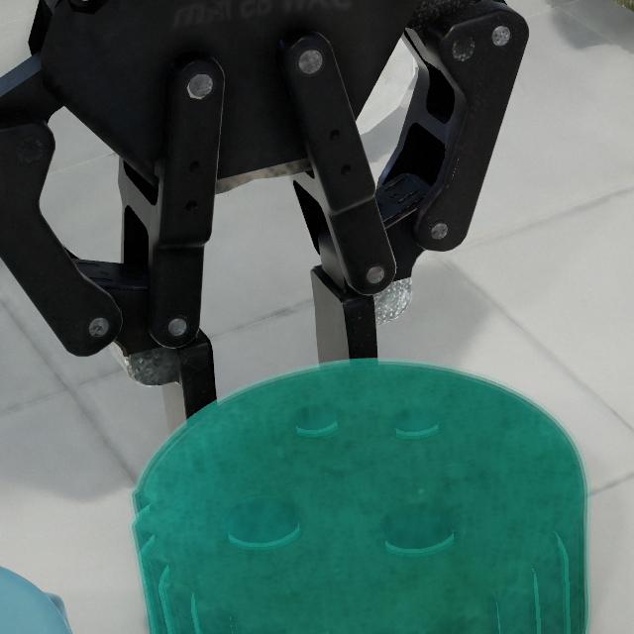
Input: Check if the point at (17,585) is closer to camera than the point at (210,154).
Output: Yep.
Input: What distance separates the point at (37,245) from the camera? Report lengths in meters. Tell me briefly.
Output: The z-distance from the camera to the point at (37,245) is 0.437 m.
Input: Depth estimate for the point at (193,168), please. Report lengths in meters. Tell me briefly.
Output: From the lens, the point at (193,168) is about 0.441 m away.
Input: Depth estimate for the point at (362,174), please. Report lengths in meters. Tell me briefly.
Output: The point at (362,174) sits 0.455 m from the camera.
Input: Distance between the point at (84,47) and the point at (193,168) please
Report lengths in meters. Tell me briefly.
Output: Between the point at (84,47) and the point at (193,168), the distance is 0.036 m.
Input: how far is it the point at (17,585) to the point at (210,154)
Report lengths in meters. Tell me briefly.
Output: The real-world distance between the point at (17,585) and the point at (210,154) is approximately 0.109 m.
